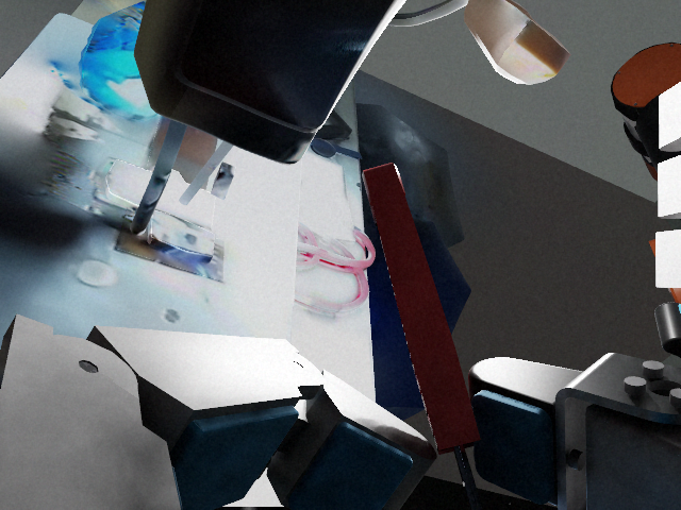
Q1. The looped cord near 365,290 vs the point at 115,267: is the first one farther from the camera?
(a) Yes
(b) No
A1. a

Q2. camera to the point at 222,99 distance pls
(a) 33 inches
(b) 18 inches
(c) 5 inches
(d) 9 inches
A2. d

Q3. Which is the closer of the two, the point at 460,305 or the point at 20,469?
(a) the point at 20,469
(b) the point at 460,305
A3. a

